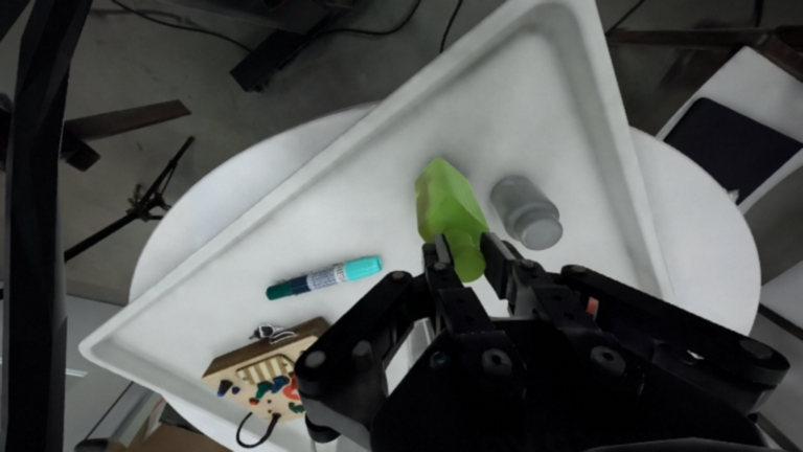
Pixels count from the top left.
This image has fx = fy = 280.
Query: lateral delta fingertips to the grey small bottle located at (533, 229)
Use m.
Result: From here, 0.063 metres to the right.
Query: How far away along the pointing direction is the grey small bottle located at (533, 229) from the gripper fingertips? Use m.
Result: It's 0.043 metres.
